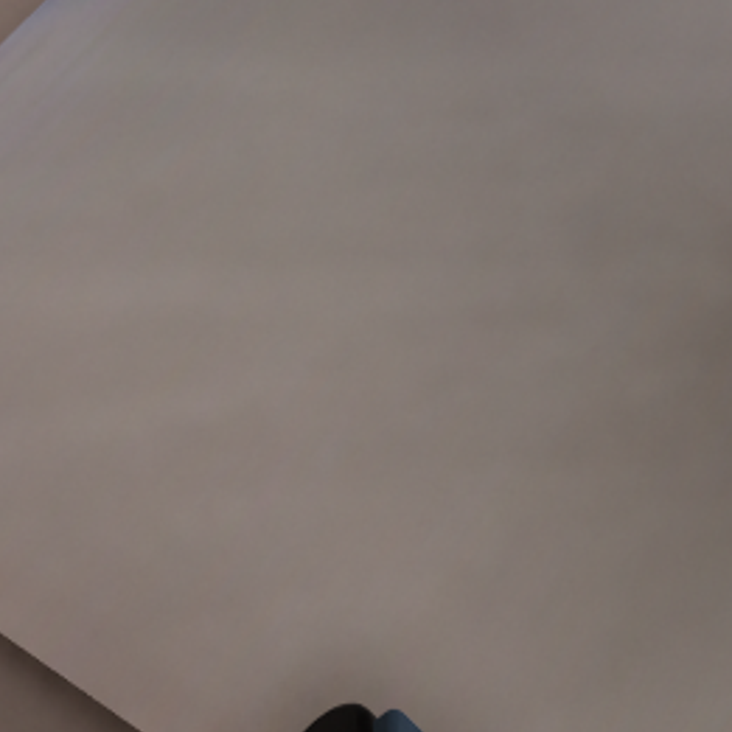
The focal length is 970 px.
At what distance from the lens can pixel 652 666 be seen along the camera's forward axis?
6.11 inches

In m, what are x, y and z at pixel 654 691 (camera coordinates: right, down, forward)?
(0.048, 0.054, 0.155)

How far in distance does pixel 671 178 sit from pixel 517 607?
78 millimetres

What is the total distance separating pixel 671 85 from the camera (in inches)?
6.51

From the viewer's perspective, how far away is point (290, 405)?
15.0cm

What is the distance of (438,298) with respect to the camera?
155 millimetres

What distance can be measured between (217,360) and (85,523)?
0.098 ft

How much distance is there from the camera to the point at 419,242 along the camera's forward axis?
15.5 centimetres

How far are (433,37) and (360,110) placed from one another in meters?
0.018

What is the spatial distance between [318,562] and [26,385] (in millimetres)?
49

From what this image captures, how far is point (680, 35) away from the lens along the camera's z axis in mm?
166

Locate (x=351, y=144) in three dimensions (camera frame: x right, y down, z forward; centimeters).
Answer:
(-0.2, -3.5, 15.5)

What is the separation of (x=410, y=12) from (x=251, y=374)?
6.5 centimetres

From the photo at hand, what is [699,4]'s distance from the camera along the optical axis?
0.168 metres

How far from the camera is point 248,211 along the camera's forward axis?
0.151 metres

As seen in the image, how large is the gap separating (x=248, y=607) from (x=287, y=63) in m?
0.084

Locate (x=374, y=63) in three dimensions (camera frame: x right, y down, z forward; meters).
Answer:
(0.002, -0.049, 0.157)

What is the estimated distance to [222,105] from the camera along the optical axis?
15.2 cm
